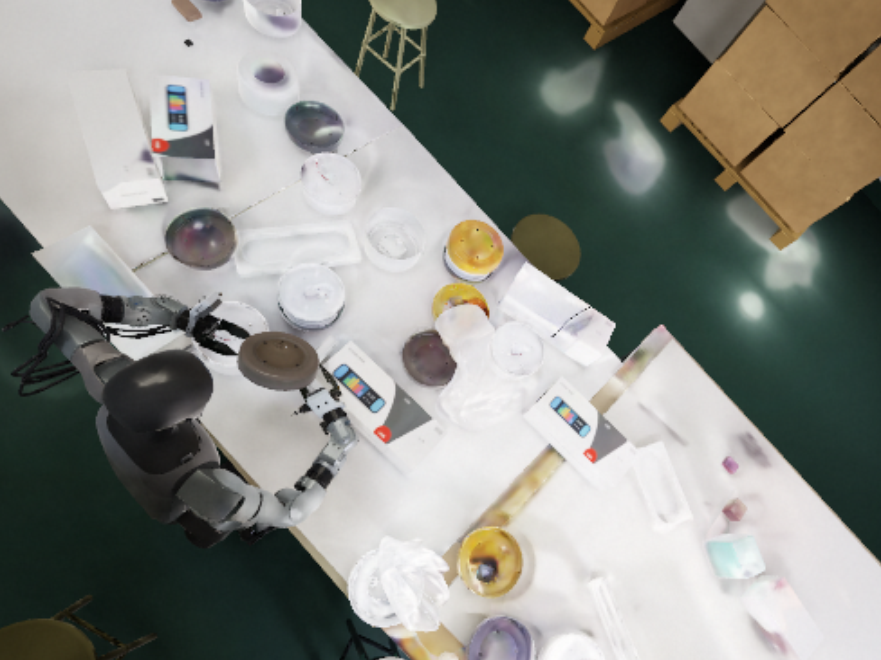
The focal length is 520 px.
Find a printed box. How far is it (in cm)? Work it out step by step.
Position in the image: (195, 146)
Edges: (182, 77), (186, 180)
Size in the image = sqrt((186 - 182)^2 + (180 - 77)^2) = 103 px
Actual size: about 27.4 cm
Depth = focal length * actual size / size in the image = 520 * 27.4 / 103 = 138.3 cm
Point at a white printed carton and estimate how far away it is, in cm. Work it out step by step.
Position in the image: (383, 404)
Edges: (328, 360), (427, 454)
Size in the image = sqrt((427 - 328)^2 + (454 - 360)^2) = 137 px
Actual size: about 34.5 cm
Depth = focal length * actual size / size in the image = 520 * 34.5 / 137 = 130.9 cm
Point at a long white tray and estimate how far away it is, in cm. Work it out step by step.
Position in the image: (320, 247)
Edges: (234, 254), (357, 242)
Size in the image = sqrt((357 - 234)^2 + (254 - 242)^2) = 124 px
Actual size: about 32.9 cm
Depth = focal length * actual size / size in the image = 520 * 32.9 / 124 = 138.0 cm
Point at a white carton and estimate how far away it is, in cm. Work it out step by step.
Position in the image: (134, 159)
Edges: (95, 70), (136, 205)
Size in the image = sqrt((136 - 95)^2 + (205 - 70)^2) = 141 px
Actual size: about 36.3 cm
Depth = focal length * actual size / size in the image = 520 * 36.3 / 141 = 133.9 cm
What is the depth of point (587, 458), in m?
1.45
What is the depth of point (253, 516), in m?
0.98
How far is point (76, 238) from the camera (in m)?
1.22
